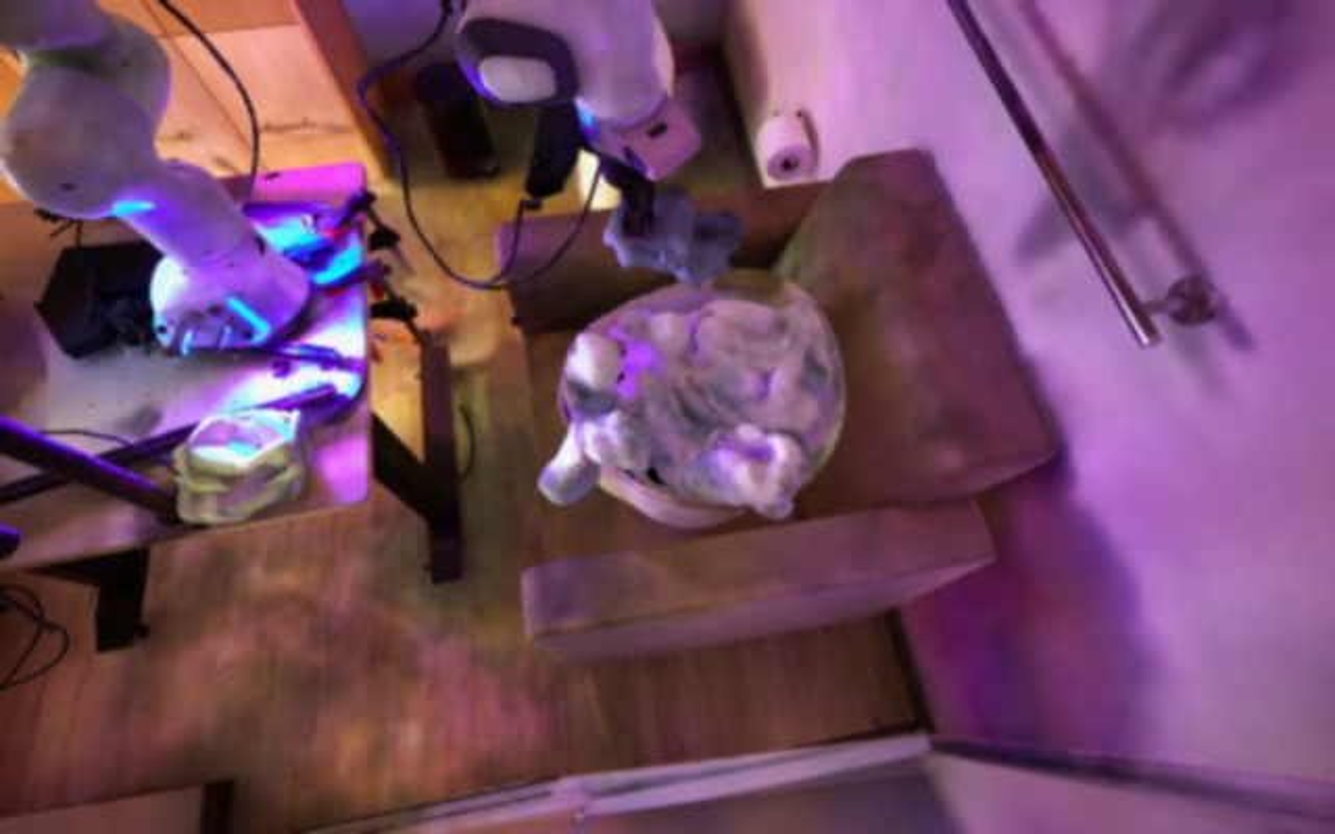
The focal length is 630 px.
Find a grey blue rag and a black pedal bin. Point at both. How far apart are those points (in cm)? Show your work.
Grey blue rag: pixel (712, 234), depth ≈ 82.4 cm
Black pedal bin: pixel (459, 149), depth ≈ 204.0 cm
Gap in the image plane ≈ 96.0 cm
Depth gap = 204.0 − 82.4 = 121.6 cm
Distance = √(gap in the image plane² + depth gap²) = √(96.0² + 121.6²) = 154.9 cm
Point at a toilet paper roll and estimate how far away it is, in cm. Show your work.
Position in the image: (770, 140)
Edges: (774, 116), (795, 179)
Apparent span = √((795 − 774)² + (179 − 116)²) = 66 px
True span ≈ 15.5 cm
Distance = focal length × true span ÷ apparent span = 630 × 15.5 ÷ 66 = 148.0 cm
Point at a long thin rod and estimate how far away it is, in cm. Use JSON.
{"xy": [1202, 301], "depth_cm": 61.2}
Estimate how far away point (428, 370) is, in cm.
174.4
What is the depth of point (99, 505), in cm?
89.5
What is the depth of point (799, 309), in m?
1.017
